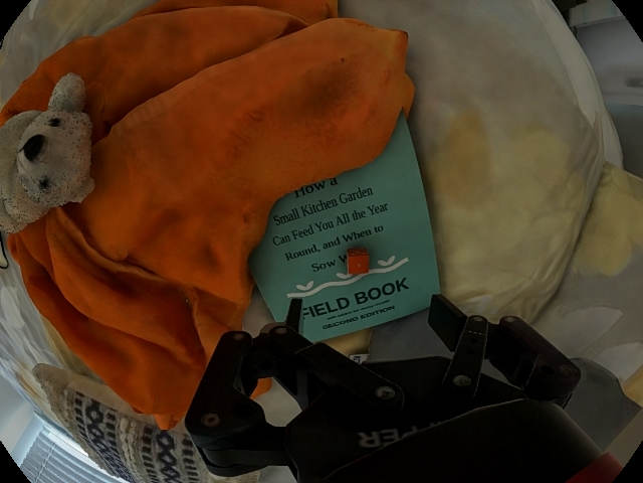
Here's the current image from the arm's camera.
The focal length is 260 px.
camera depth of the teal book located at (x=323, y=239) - 21.0 cm
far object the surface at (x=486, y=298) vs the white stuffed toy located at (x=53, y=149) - the surface at (x=486, y=298)
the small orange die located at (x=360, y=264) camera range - 20.0 cm
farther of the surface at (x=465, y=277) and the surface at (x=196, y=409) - the surface at (x=465, y=277)
